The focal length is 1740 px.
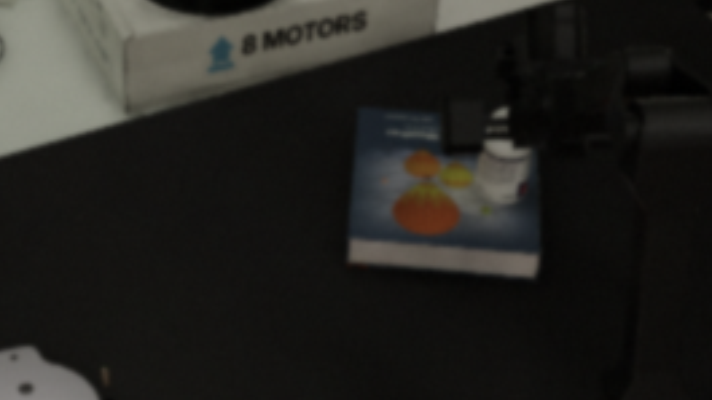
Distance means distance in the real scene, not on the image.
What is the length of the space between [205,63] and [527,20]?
22.30 inches

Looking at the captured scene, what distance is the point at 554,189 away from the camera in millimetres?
2041

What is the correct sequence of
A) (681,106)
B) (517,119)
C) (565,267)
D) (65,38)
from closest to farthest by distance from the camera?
(681,106) → (517,119) → (565,267) → (65,38)

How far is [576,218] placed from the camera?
6.572 ft

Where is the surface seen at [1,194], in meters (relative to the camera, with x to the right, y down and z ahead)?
(-0.404, -0.007, 1.971)

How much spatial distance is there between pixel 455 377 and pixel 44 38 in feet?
2.58

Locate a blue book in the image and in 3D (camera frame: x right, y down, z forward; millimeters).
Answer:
(404, 178), at (54, -24, 1968)

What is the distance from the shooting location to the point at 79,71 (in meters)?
2.21

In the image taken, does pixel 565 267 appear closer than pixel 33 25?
Yes

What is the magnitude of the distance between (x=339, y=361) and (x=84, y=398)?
0.27 meters

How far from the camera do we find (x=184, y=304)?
1853 millimetres

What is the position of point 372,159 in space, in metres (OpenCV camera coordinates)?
(0.018, -0.046, 1.991)

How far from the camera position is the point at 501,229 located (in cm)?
191.1

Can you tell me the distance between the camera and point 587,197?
2.03m

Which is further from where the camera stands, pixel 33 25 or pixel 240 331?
pixel 33 25

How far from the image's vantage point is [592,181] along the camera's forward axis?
2057 mm

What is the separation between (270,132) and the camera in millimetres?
2089

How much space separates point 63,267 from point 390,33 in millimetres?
584
